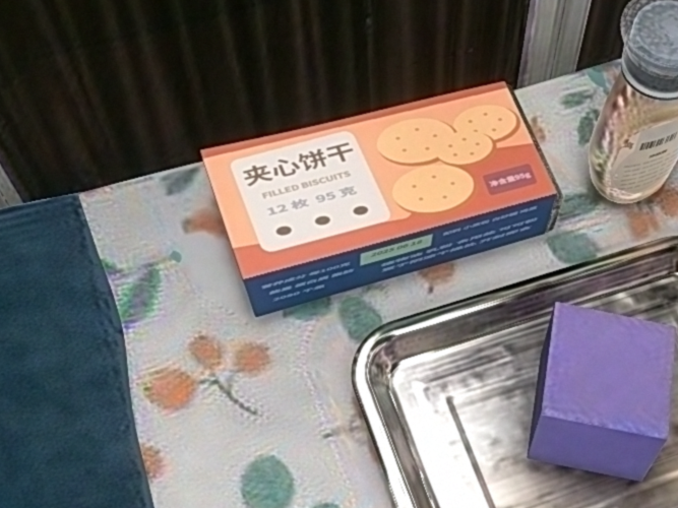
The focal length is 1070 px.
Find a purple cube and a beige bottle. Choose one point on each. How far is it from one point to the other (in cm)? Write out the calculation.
Purple cube: at (586, 380), depth ≈ 58.2 cm
Beige bottle: at (626, 121), depth ≈ 64.3 cm
Difference across the image ≈ 15.5 cm
Depth difference = 64.3 - 58.2 = 6.1 cm
Distance = sqrt(difference across the image^2 + depth difference^2) = sqrt(15.5^2 + 6.1^2) = 16.7 cm
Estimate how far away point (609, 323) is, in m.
0.599
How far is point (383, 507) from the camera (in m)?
0.615
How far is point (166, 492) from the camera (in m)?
0.609
